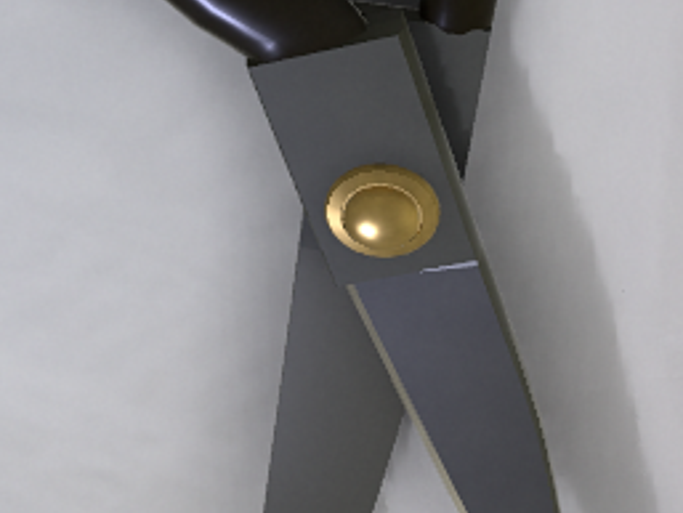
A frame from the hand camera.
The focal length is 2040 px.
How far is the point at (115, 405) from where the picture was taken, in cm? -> 36.7 cm
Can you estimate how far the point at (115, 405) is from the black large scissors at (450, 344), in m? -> 0.070 m
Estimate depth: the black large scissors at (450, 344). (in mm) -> 331 mm
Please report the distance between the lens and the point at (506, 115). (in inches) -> 12.7 in
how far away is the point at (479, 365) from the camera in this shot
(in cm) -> 33.3 cm
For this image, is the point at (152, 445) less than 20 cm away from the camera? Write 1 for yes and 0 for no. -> 0
